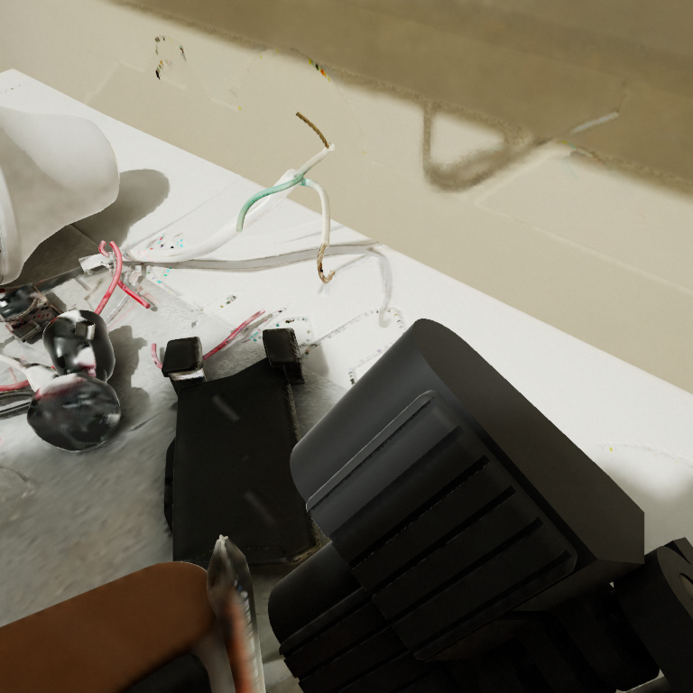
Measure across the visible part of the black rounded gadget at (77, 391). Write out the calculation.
Physical span ≈ 8.0 cm
Opposite edges: (66, 451), (94, 312)
Apparent span = √((94 − 66)² + (451 − 312)²) = 142 px
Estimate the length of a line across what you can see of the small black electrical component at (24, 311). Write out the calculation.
Physical span ≈ 2.7 cm
Opposite edges: (8, 324), (44, 296)
Apparent span = √((44 − 8)² + (324 − 296)²) = 46 px
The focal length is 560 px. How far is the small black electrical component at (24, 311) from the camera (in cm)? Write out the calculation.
Distance = focal length × physical span ÷ apparent span = 560 × 2.7 ÷ 46 = 32.9 cm
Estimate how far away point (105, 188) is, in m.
0.394
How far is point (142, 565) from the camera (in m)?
0.258
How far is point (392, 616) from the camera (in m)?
0.058
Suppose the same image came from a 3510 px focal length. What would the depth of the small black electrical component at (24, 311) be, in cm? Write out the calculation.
Distance = focal length × physical span ÷ apparent span = 3510 × 2.7 ÷ 46 = 206.0 cm
